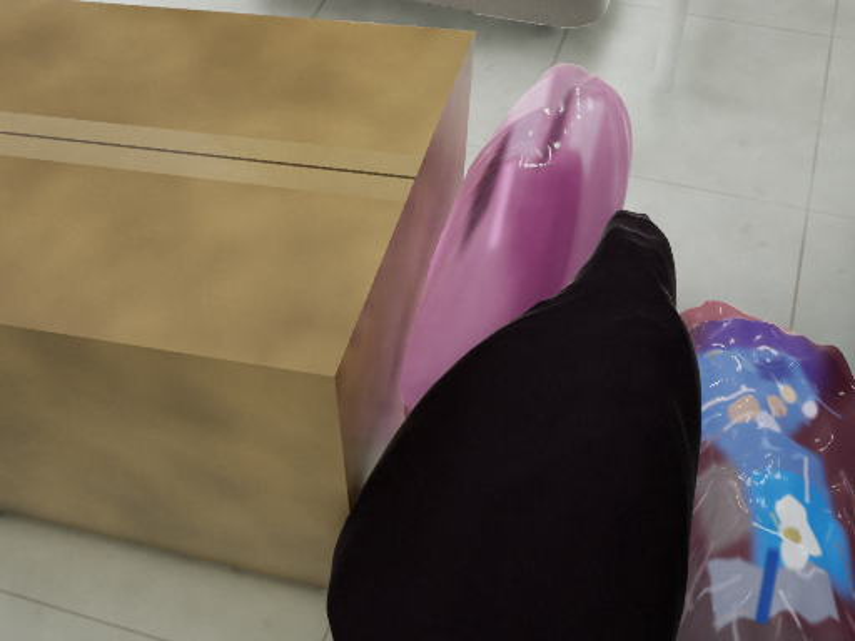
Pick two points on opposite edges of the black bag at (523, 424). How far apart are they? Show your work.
Actual size: about 22.2 cm
Edge pixels: (400, 424), (700, 424)
Apparent size = 700 - 400 = 300 px
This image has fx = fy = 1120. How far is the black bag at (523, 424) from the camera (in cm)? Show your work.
Depth = focal length * actual size / apparent size = 1120 * 22.2 / 300 = 82.9 cm
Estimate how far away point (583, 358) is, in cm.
82.8
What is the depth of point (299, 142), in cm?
84.3
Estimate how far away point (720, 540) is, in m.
0.83
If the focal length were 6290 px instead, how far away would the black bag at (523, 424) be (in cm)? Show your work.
Depth = focal length * actual size / apparent size = 6290 * 22.2 / 300 = 465.5 cm
